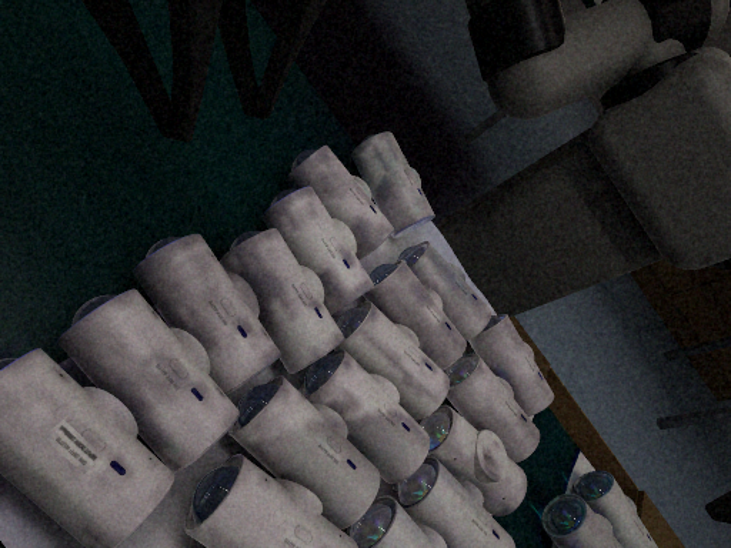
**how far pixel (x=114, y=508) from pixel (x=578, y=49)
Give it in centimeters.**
Approx. 50.7 cm

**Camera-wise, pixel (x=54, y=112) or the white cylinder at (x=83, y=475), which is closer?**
The white cylinder at (x=83, y=475)

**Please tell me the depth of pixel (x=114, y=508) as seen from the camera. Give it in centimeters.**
Approx. 22.3 cm

